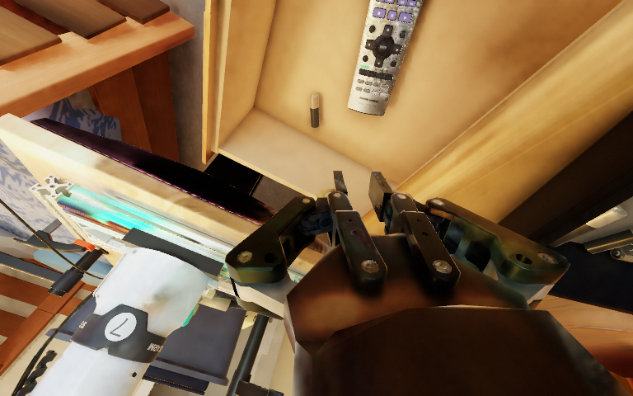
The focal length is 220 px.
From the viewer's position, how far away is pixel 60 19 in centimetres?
57.0

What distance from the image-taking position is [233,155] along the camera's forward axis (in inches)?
11.56

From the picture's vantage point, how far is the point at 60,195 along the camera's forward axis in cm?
37.1

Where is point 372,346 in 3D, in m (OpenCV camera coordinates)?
(0.011, 0.029, 0.043)

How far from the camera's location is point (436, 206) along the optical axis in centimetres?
11.9

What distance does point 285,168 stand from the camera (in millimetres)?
319

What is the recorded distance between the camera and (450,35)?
0.784ft

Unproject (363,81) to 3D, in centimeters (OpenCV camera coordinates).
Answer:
(5.9, -14.4, 27.2)

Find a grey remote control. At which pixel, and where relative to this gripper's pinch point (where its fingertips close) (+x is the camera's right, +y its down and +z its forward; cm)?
[372,80], offset (3.8, -13.2, 9.5)

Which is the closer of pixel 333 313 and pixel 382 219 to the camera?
pixel 333 313

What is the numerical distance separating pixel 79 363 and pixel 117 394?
0.065 m

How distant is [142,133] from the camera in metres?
0.897

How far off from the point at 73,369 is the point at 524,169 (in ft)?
1.747

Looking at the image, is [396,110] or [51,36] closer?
[396,110]

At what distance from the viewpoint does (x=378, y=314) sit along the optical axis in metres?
0.068

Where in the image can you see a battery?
(316,104)

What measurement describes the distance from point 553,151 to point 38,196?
0.663m

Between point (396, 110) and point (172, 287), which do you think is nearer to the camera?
point (396, 110)

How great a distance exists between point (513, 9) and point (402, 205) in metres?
0.256
